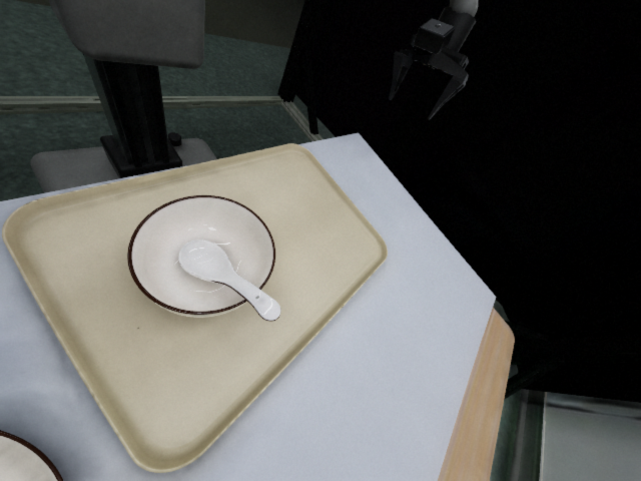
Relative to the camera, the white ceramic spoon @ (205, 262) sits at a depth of 23.5 cm.
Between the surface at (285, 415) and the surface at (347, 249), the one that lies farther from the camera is the surface at (347, 249).
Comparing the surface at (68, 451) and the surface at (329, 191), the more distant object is the surface at (329, 191).
